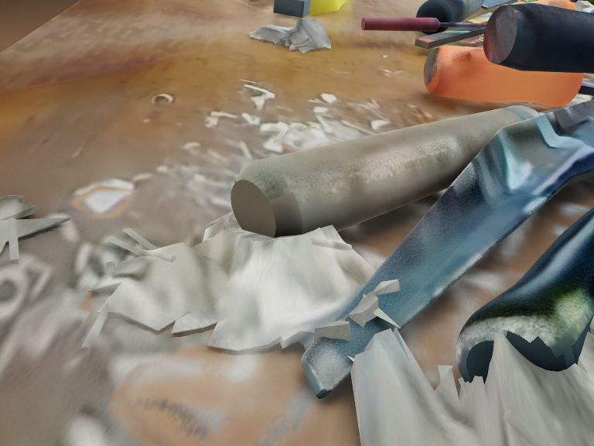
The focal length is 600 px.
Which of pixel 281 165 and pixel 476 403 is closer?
pixel 476 403

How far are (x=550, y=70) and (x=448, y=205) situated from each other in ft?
0.472

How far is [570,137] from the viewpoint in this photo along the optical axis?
0.793ft

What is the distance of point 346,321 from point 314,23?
0.297 m

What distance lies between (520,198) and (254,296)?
0.099 metres

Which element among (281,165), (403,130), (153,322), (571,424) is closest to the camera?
(571,424)

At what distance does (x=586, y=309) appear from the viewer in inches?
4.90

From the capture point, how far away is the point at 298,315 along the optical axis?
14.4cm

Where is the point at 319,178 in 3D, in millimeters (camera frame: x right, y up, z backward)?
(6, 12, -164)

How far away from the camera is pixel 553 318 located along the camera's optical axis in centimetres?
11.6

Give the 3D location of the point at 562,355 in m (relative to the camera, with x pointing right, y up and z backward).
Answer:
(0.050, -0.025, -0.113)

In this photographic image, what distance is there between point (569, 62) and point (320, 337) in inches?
8.46

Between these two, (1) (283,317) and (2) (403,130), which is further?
(2) (403,130)

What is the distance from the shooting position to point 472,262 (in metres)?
0.163

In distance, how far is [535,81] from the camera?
302 mm

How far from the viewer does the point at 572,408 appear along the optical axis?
10.9 cm

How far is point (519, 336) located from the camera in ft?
0.375
